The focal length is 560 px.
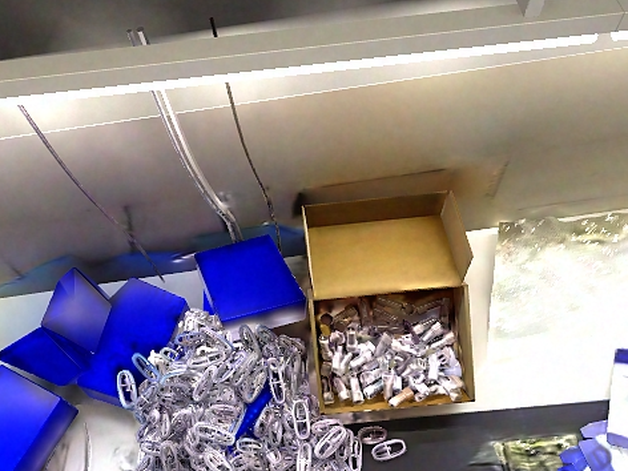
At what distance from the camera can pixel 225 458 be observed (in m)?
1.094

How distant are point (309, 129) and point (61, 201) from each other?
52.4 centimetres

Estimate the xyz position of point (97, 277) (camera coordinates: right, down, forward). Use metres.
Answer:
(-0.546, 0.106, 1.393)

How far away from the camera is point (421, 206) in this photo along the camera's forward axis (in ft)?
3.985

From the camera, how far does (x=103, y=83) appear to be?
72.1cm

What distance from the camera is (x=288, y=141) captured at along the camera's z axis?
1.064 metres

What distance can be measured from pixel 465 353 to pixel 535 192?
1.420 ft

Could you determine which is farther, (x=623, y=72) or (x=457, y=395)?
(x=457, y=395)

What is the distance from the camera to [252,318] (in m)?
1.197

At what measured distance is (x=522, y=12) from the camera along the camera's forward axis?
71.8 centimetres

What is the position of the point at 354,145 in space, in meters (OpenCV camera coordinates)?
(0.078, -0.176, 1.104)

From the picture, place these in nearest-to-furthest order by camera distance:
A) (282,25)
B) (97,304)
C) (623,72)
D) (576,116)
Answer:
(282,25) < (623,72) < (576,116) < (97,304)

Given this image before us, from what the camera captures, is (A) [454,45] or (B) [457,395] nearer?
(A) [454,45]

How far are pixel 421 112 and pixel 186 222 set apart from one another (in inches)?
21.92

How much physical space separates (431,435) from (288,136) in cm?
69.6

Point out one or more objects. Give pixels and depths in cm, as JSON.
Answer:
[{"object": "clear plastic bag", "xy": [547, 254], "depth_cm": 138.2}]

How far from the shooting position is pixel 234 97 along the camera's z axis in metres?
0.951

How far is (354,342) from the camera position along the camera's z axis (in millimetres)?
1197
